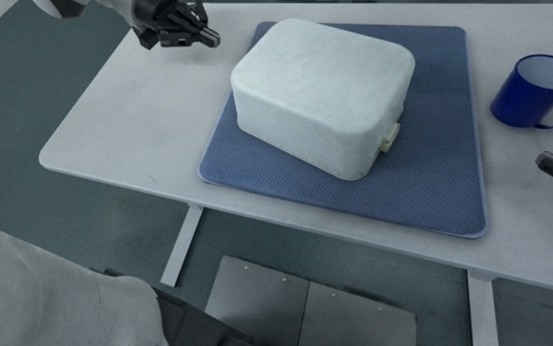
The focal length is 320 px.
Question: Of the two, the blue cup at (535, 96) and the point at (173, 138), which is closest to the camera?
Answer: blue cup at (535, 96)

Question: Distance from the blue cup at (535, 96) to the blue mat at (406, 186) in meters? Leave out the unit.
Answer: 0.219

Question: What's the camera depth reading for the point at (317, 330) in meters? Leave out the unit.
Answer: 1.092

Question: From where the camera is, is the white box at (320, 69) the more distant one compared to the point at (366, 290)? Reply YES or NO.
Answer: NO

